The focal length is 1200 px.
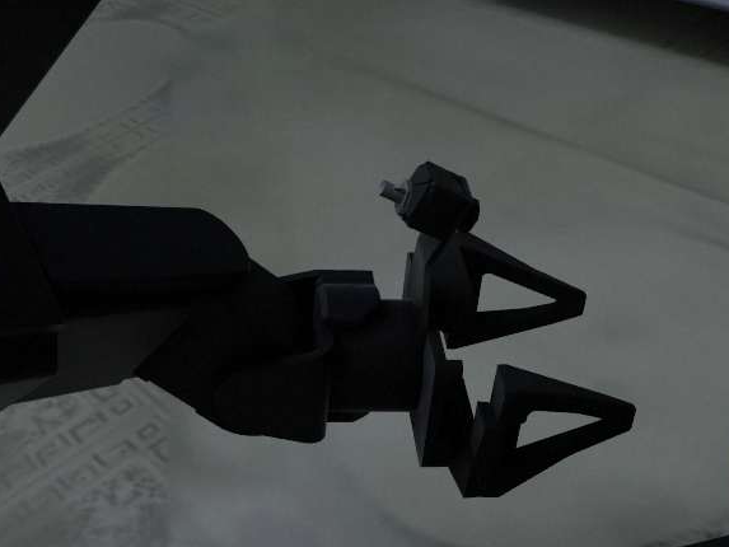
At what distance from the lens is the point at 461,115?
134.4 cm

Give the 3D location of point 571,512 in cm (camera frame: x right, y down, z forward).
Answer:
(14.5, 16.7, 83.9)

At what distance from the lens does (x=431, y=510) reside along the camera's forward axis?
0.869m

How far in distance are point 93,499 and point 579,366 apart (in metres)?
0.402

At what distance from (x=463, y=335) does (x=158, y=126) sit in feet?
2.979

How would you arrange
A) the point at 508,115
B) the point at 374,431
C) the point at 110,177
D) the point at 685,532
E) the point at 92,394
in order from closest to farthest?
the point at 685,532, the point at 374,431, the point at 92,394, the point at 508,115, the point at 110,177

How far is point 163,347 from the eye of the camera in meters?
0.557

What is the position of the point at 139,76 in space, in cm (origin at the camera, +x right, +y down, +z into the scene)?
(-30.6, -26.7, 163.3)

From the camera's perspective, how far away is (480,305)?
1.053m

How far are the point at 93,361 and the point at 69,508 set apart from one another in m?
0.494

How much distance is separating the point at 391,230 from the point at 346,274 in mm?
570

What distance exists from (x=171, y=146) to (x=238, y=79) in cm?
16.7

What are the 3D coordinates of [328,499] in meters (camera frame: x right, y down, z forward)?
(-0.027, 0.170, 0.902)

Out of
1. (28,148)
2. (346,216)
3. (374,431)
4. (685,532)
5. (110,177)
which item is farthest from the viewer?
(28,148)

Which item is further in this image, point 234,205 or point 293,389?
point 234,205

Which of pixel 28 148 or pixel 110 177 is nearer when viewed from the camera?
pixel 110 177

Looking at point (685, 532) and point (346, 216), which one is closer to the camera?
point (685, 532)

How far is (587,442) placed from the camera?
1.902 feet

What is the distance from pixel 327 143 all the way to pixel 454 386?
2.729 ft

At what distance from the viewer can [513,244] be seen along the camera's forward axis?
3.665 ft

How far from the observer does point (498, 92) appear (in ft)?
4.490

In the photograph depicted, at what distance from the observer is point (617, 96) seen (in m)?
1.300

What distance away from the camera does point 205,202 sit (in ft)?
4.301
